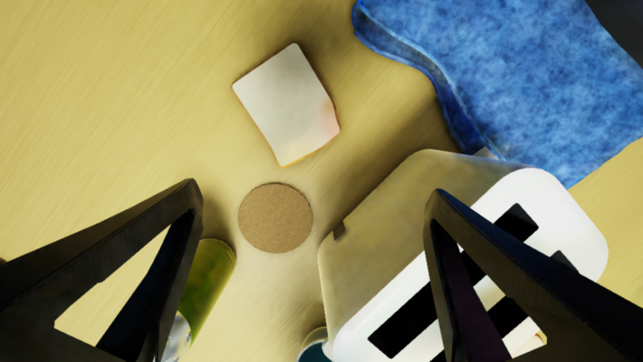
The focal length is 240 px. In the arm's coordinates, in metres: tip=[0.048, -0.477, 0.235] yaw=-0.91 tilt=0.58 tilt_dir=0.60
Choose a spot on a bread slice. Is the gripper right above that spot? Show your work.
Bread slice: pixel (289, 135)
Where the gripper would land: (310, 156)
Error right in the picture ≈ -0.028 m
Error up in the picture ≈ 0.026 m
Picture right, in the arm's axes = (cos(yaw), sin(yaw)) = (cos(-0.91), sin(-0.91)) = (0.614, -0.790)
Picture up, in the arm's axes = (-sin(yaw), cos(yaw)) = (0.790, 0.614)
Move = error right × picture right + error up × picture up = -0.028 × (0.614, -0.790) + 0.026 × (0.790, 0.614) = (0.003, 0.038) m
New position = tip + move = (0.048, -0.477) + (0.003, 0.038) = (0.051, -0.439) m
Distance to move = √(0.003² + 0.038²) = 0.038 m
Lined up (within 0.02 m)? 0.038 ≥ 0.02, so no
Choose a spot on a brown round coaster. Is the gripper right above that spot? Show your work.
Brown round coaster: pixel (276, 225)
Where the gripper would land: (310, 156)
Error right in the picture ≈ -0.044 m
Error up in the picture ≈ -0.097 m
Picture right, in the arm's axes = (cos(yaw), sin(yaw)) = (cos(-0.91), sin(-0.91)) = (0.614, -0.790)
Picture up, in the arm's axes = (-sin(yaw), cos(yaw)) = (0.790, 0.614)
Move = error right × picture right + error up × picture up = -0.044 × (0.614, -0.790) + (-0.097) × (0.790, 0.614) = (-0.104, -0.025) m
New position = tip + move = (0.048, -0.477) + (-0.104, -0.025) = (-0.056, -0.502) m
Distance to move = √((-0.104)² + (-0.025)²) = 0.107 m
Lined up (within 0.02 m)? 0.107 ≥ 0.02, so no
